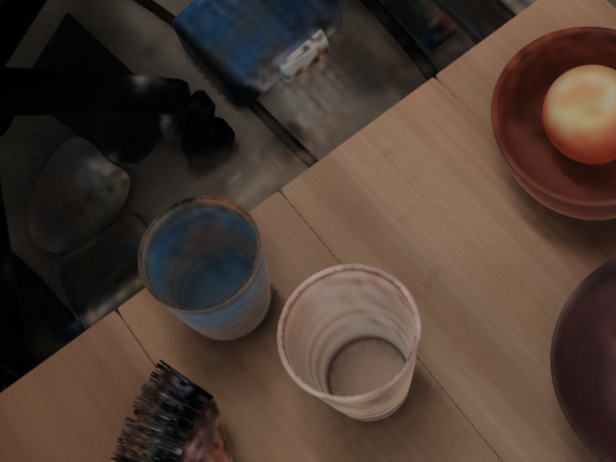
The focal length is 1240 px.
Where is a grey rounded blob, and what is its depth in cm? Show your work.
Pixel: (68, 178)
Edges: (35, 244), (106, 158)
Apparent size = √((106 − 35)² + (244 − 158)²) = 112 px
Real size ≈ 12.6 cm
Distance = focal length × real size / apparent size = 1240 × 12.6 / 112 = 139.5 cm
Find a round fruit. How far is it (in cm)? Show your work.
Pixel: (587, 127)
Edges: (592, 64), (592, 164)
Apparent size = 164 − 64 = 100 px
Real size ≈ 7.1 cm
Distance = focal length × real size / apparent size = 1240 × 7.1 / 100 = 88.0 cm
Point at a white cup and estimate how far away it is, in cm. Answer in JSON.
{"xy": [368, 375], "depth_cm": 85.2}
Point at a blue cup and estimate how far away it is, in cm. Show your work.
Pixel: (192, 272)
Edges: (155, 217), (268, 310)
Apparent size = √((268 − 155)² + (310 − 217)²) = 146 px
Real size ≈ 10.5 cm
Distance = focal length × real size / apparent size = 1240 × 10.5 / 146 = 89.2 cm
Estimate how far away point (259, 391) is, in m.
0.857
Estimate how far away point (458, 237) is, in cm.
90.2
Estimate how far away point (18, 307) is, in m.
1.286
